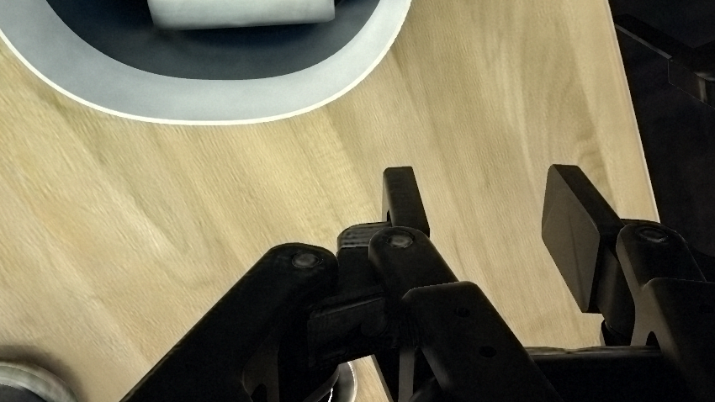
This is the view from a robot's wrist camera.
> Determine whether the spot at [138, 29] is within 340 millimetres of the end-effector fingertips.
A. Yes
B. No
A
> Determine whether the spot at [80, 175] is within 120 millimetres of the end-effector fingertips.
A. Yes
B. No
B
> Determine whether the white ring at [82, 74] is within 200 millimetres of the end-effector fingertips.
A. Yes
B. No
A
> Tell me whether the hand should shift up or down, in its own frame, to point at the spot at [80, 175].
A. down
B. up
A
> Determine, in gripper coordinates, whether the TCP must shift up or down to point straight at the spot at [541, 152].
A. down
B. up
A
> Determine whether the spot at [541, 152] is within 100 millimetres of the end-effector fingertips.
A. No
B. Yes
A
